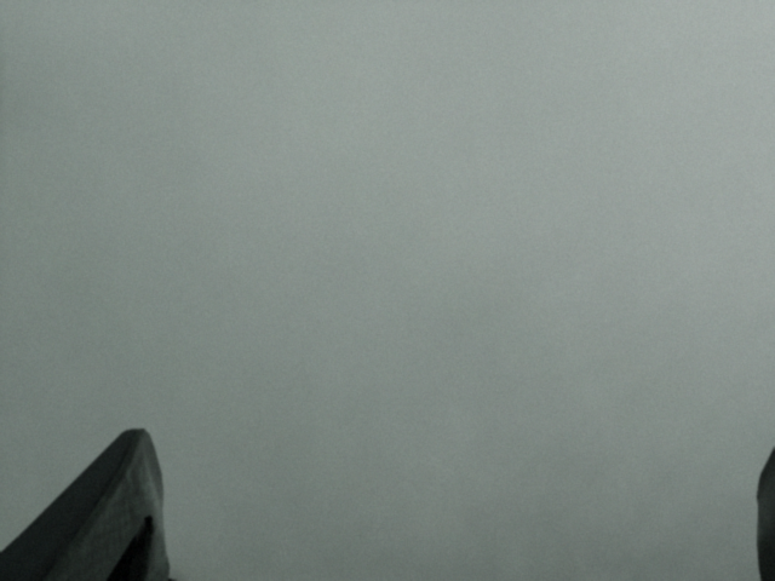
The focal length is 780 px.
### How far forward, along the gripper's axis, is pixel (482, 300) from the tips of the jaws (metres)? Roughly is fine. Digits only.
0.22

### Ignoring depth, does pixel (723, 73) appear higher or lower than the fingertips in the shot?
higher

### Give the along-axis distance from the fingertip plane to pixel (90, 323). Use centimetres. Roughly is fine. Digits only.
21

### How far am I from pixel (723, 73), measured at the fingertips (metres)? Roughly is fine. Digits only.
0.31

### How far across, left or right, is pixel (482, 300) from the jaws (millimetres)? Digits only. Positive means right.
+35

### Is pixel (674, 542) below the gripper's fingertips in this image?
yes

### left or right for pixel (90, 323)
left

